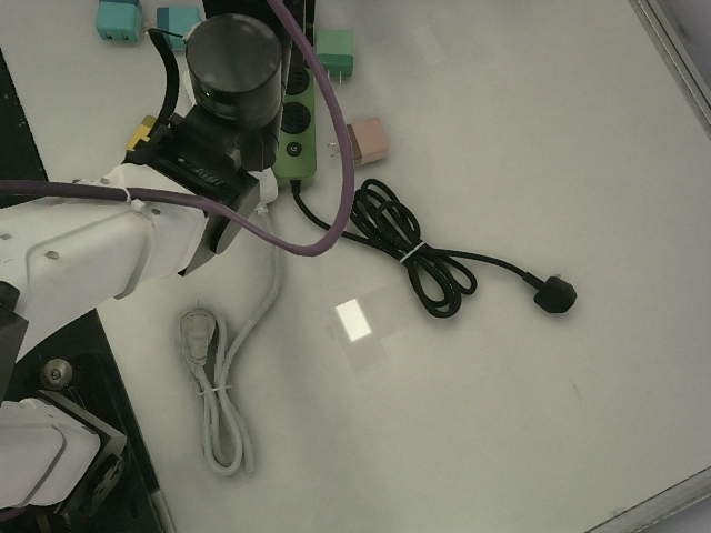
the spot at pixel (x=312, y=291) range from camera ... 26 inches
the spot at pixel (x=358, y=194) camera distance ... 26 inches
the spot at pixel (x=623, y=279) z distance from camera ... 27 inches
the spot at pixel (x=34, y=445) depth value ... 14 inches
